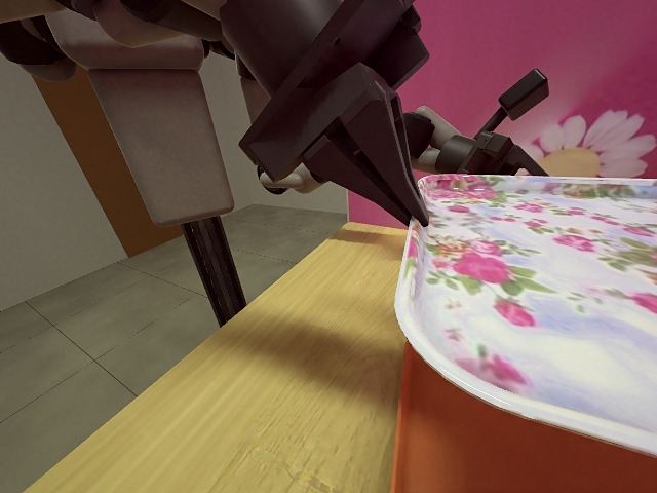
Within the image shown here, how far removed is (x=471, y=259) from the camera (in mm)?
122

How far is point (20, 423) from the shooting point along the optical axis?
1001mm

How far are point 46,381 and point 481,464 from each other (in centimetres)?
184.4

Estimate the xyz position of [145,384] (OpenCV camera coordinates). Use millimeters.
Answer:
(-845, 637, 1113)

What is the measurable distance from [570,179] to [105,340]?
1.98 m

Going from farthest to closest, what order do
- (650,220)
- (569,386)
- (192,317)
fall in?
1. (192,317)
2. (650,220)
3. (569,386)

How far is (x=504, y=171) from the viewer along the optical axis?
0.29 metres

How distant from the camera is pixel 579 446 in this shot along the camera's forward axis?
8.10 inches

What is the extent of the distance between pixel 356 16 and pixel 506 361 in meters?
0.13

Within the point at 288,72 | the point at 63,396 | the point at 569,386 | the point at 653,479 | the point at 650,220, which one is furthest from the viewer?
the point at 63,396

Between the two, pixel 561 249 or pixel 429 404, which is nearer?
pixel 561 249

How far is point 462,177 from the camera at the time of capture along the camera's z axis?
223 mm

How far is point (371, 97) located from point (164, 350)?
5.248ft

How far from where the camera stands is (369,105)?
0.328 ft

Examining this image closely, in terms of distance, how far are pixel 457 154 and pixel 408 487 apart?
35.4cm

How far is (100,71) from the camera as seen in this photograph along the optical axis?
386mm

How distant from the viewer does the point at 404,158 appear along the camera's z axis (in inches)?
5.73

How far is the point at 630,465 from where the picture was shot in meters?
0.19

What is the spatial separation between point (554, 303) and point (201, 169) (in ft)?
1.87

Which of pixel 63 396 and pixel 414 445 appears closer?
pixel 414 445

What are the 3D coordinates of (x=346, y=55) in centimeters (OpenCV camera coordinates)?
(0.9, -9.1, 11.5)

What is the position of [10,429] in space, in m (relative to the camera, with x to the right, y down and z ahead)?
(-1.293, 0.746, 0.982)

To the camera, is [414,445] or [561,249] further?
[414,445]
